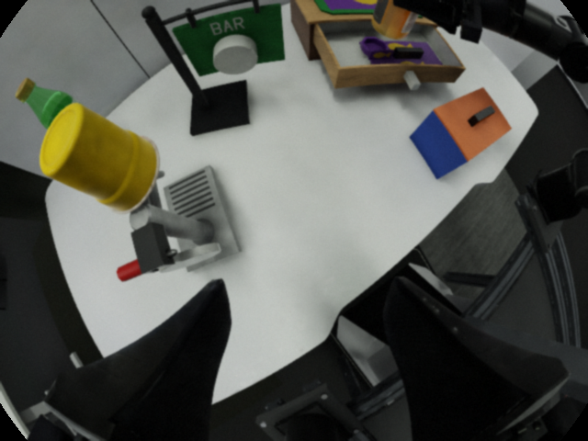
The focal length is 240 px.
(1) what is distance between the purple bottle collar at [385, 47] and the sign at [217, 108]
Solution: 299 millimetres
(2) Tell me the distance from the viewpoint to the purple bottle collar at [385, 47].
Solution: 301 millimetres
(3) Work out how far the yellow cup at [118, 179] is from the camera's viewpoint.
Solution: 138 millimetres
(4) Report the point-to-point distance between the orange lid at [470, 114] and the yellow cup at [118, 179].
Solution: 422 millimetres
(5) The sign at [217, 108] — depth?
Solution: 350 millimetres
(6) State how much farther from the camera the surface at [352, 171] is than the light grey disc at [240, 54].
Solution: 111 millimetres
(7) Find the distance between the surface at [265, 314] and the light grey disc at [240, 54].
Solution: 341 millimetres
